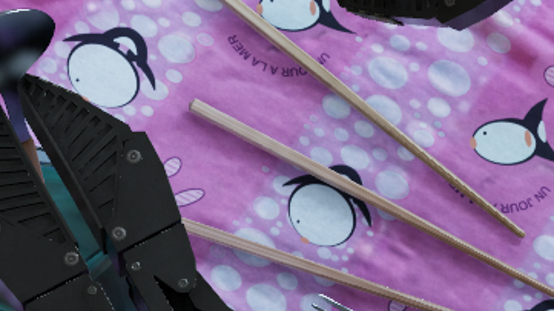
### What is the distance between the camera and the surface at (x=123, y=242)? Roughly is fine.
About 40 cm

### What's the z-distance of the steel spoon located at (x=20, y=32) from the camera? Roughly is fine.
About 39 cm

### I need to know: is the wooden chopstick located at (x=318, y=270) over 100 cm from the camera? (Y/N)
N

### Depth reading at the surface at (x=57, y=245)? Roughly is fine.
About 39 cm

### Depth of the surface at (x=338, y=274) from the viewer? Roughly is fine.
About 69 cm

